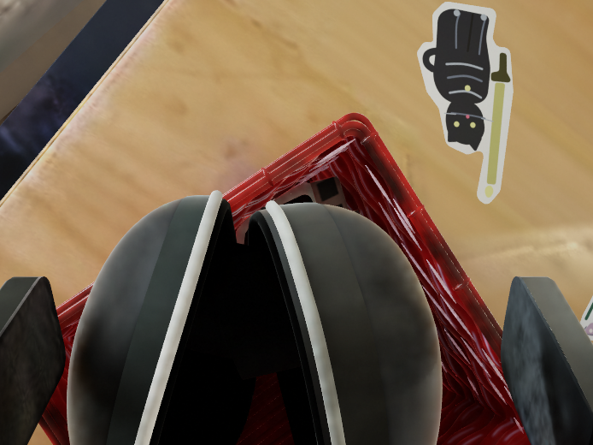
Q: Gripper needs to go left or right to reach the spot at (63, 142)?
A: Left
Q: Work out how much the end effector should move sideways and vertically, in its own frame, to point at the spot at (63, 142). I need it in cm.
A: Left 9.9 cm, then down 2.1 cm
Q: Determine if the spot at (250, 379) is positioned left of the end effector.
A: Yes
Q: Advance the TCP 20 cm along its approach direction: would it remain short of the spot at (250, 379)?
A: No
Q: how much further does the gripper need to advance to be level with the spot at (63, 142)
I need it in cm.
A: 13.8 cm
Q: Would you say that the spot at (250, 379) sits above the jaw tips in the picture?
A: No
